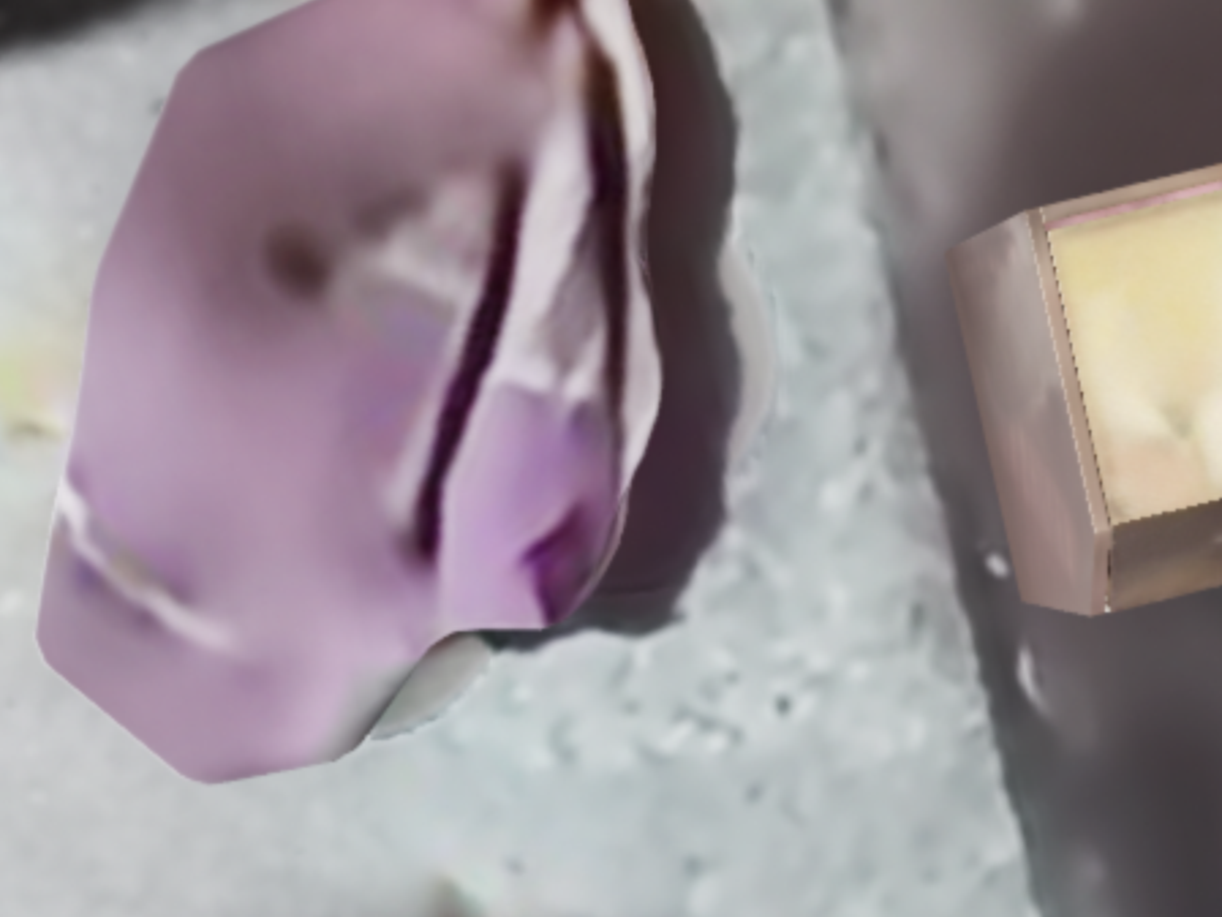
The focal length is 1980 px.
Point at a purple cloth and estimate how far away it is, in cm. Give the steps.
Position in the image: (464, 308)
Edge pixels: (84, 330), (652, 428)
Apparent size = sqrt((652 - 84)**2 + (428 - 330)**2) = 576 px
Real size ~ 14.8 cm
Distance from the camera = focal length * real size / apparent size = 1980 * 14.8 / 576 = 50.9 cm
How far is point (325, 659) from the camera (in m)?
0.490
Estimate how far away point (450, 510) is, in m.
0.482
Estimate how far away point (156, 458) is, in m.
0.489
